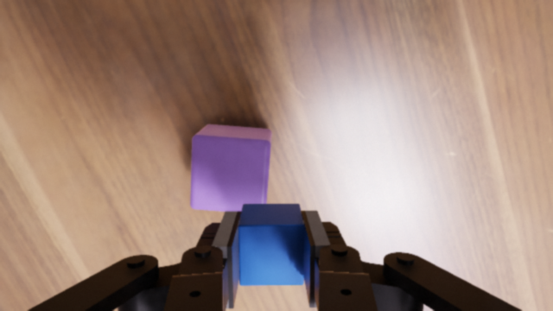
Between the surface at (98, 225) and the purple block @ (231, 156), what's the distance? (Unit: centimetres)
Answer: They're about 11.7 cm apart.
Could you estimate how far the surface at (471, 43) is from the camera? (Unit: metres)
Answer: Roughly 0.223 m from the viewpoint.
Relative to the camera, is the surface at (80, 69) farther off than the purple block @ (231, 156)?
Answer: Yes
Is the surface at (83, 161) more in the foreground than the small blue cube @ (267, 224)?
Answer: No
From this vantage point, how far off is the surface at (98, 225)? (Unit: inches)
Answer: Around 9.9 in.
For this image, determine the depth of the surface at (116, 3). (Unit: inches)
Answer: 8.6 in, roughly.
